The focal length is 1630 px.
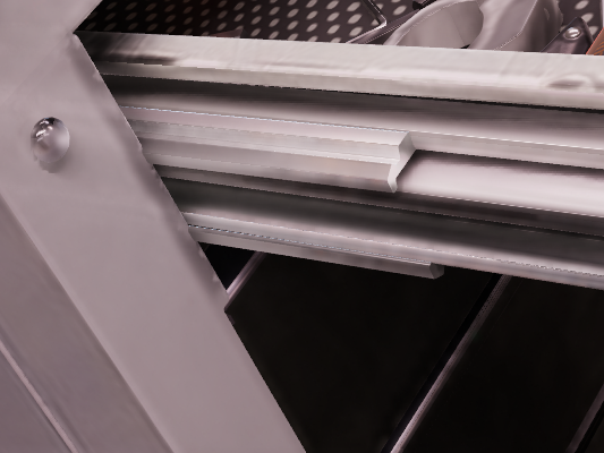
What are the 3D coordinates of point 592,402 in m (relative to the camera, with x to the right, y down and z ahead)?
(0.091, 0.055, 0.513)

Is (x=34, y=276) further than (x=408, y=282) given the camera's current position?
No

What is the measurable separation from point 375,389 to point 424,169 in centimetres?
12.2

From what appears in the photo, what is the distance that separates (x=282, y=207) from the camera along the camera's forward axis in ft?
1.157

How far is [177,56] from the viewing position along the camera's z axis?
0.344m

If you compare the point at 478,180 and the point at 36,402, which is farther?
the point at 36,402

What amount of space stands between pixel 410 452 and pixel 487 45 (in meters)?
0.128

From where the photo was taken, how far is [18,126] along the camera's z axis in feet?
1.049

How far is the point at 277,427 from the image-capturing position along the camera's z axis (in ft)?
1.294

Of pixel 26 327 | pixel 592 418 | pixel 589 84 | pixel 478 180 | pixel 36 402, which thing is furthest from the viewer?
pixel 592 418

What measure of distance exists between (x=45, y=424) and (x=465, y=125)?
0.478ft

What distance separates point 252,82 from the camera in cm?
33.2

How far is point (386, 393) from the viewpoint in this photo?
1.404 ft

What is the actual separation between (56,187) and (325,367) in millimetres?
104

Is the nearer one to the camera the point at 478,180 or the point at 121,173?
the point at 478,180

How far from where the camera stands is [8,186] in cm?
31.9

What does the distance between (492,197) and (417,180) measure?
18 mm

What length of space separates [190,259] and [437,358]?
0.356 feet

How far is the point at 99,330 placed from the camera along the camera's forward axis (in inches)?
13.53

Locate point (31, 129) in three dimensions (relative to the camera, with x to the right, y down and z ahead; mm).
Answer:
(-54, -19, 322)

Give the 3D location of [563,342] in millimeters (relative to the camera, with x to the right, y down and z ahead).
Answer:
(79, 35, 492)

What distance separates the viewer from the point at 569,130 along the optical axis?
0.294 meters

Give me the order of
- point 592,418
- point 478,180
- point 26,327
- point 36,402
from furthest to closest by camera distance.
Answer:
point 592,418
point 36,402
point 26,327
point 478,180
